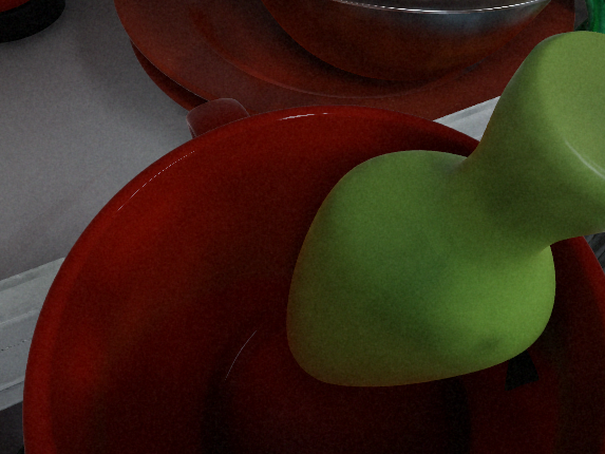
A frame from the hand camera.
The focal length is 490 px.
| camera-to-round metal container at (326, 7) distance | 0.196m |
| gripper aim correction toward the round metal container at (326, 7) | left 0.006m, up 0.070m |
